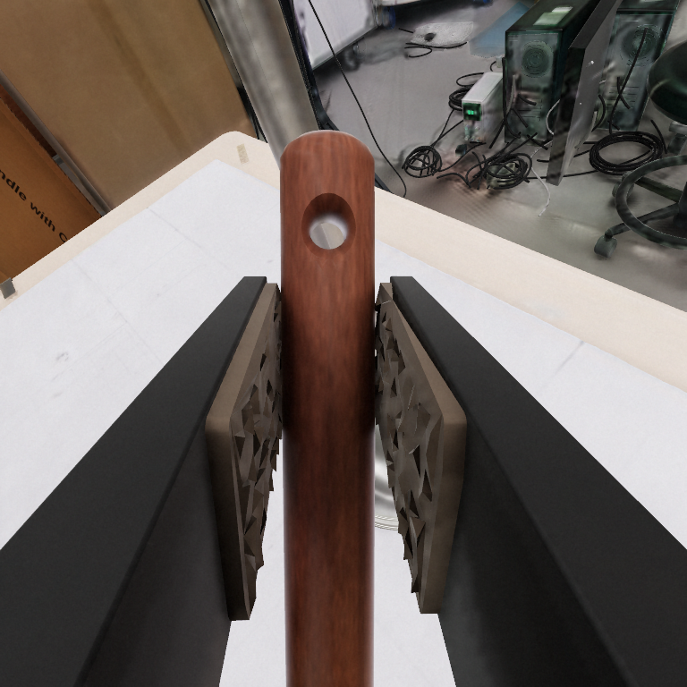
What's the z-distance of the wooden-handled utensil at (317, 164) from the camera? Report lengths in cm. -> ~6.9 centimeters.
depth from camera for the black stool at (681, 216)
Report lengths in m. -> ~1.104 meters.
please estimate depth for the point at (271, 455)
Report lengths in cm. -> ~6.5 centimeters.
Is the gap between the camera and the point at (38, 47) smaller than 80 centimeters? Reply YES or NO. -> NO.
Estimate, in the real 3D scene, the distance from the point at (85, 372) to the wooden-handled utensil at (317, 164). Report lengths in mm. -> ~504 millimeters.
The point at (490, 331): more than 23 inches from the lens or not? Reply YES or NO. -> NO.
